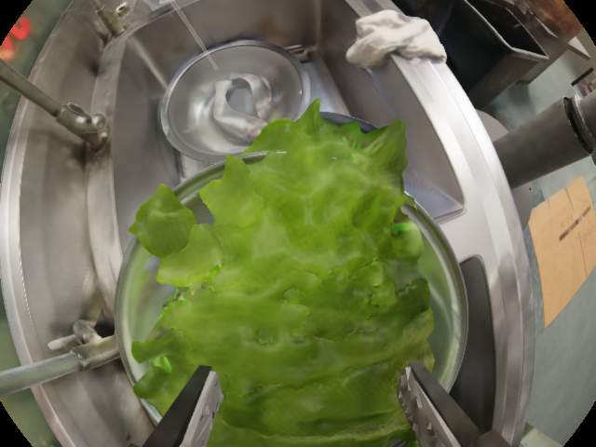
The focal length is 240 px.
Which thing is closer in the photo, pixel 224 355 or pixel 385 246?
pixel 224 355

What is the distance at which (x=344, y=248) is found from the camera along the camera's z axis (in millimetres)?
150

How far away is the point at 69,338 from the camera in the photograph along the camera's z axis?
149 mm

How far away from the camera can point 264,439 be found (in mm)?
123

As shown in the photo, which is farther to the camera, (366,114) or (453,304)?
(366,114)

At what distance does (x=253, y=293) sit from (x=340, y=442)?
0.433 feet

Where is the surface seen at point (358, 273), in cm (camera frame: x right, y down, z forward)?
(4.0, 3.3, 15.1)

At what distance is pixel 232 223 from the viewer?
0.154 m

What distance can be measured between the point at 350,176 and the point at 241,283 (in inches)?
3.72

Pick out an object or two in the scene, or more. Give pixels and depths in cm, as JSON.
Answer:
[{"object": "metal tap", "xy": [66, 362], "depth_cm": 10.9}, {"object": "white cloth", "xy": [405, 42], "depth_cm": 23.7}]

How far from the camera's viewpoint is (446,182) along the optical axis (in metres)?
0.255

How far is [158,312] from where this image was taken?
18.7 centimetres

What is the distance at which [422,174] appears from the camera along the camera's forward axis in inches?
12.04

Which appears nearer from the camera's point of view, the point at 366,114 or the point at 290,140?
the point at 290,140

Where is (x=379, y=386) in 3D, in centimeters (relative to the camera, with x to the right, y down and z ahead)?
(5.3, 10.7, 12.4)

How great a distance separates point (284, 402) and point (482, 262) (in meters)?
0.256

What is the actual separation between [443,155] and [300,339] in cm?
25.5

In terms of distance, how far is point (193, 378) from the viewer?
0.058 metres
